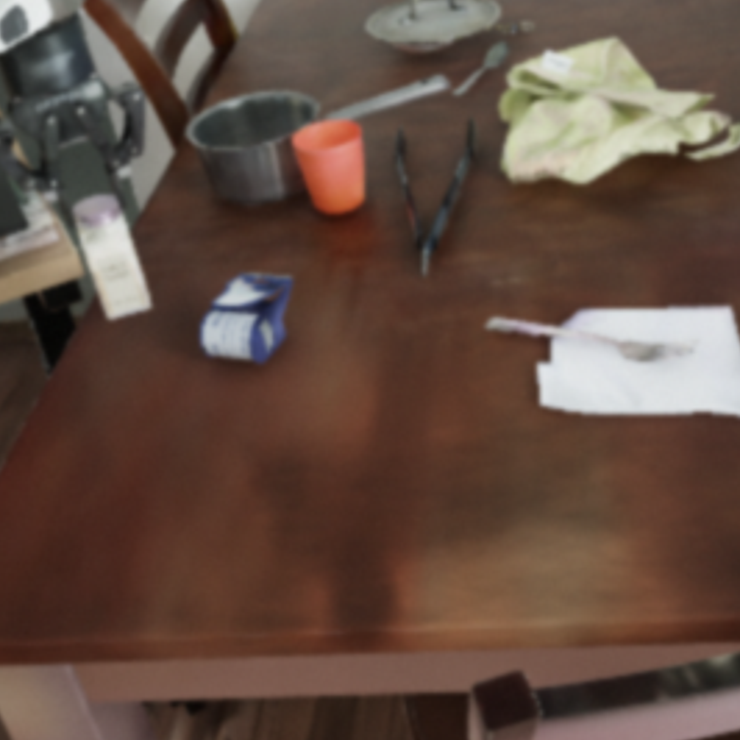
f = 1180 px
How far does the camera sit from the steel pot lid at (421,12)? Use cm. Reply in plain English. It's about 167.6 centimetres away.
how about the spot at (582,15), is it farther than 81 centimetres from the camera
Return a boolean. True
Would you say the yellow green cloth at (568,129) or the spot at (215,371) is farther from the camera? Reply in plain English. The yellow green cloth at (568,129) is farther.
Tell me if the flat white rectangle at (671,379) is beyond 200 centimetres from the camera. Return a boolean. False
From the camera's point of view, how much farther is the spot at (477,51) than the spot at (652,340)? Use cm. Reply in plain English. Roughly 61.5 centimetres.
